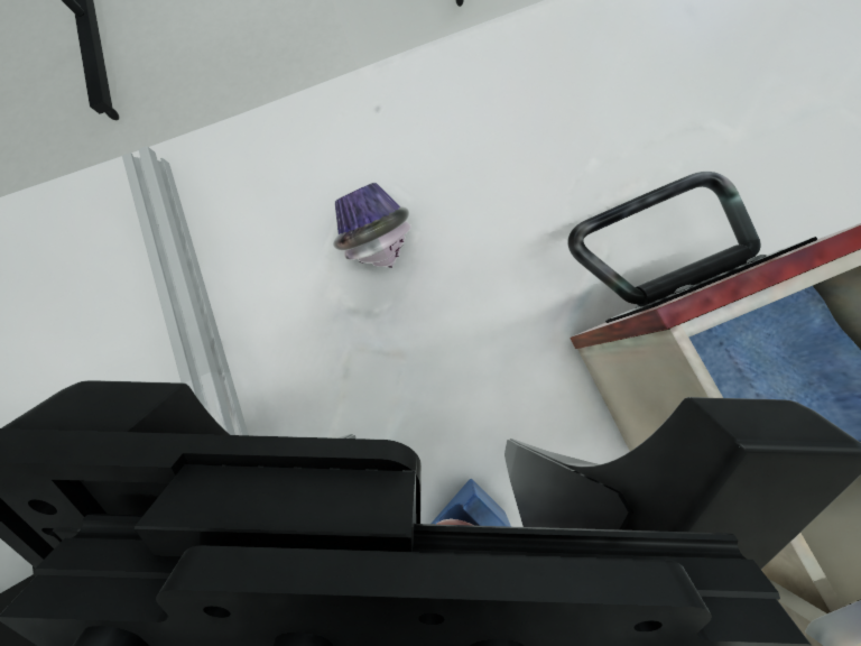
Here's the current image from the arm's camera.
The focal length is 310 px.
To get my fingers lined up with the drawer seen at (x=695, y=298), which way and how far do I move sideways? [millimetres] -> 108 mm to the right
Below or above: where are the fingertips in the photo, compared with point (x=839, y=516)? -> above
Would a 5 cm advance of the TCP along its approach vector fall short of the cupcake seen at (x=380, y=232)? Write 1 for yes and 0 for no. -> 1
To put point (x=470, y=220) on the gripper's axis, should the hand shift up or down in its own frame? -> up
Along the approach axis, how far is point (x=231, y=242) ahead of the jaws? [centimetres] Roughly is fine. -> 13 cm
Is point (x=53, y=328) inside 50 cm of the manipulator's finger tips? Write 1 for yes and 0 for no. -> 1
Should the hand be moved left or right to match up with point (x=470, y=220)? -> right
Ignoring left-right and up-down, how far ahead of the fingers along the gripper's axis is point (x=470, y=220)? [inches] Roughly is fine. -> 5 in
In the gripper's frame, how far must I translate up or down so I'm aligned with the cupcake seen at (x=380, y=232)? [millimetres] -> 85 mm up
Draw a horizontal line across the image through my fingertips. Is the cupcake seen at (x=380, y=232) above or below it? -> above
